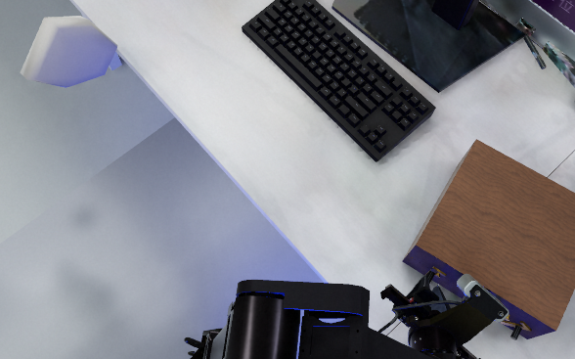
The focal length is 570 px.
**Depth estimate for the keyboard @ 346,86, please. Measure in centimetres.**
99.3 cm

**Which of these is closer to the viewer: the chest @ 509,238 or the spot at 416,177?**
the chest @ 509,238

**How much distance lies between the chest @ 509,238 and the keyboard @ 346,86, point to point (centimetres)?**
36.5 cm

**How far is the spot at 464,244 from me, looking through this camera (centimetres)?**
82.1 cm

**distance camera the spot at 352,95
Measure in centimetres.**
99.2 cm

